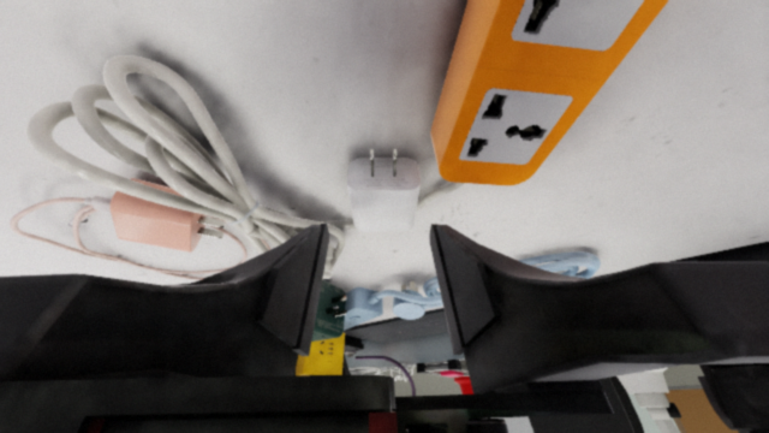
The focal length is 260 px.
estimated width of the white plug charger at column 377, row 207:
0.040 m.
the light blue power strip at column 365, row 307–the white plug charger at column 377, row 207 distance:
0.198 m.
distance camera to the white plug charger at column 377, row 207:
0.157 m.
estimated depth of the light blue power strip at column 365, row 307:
0.316 m.
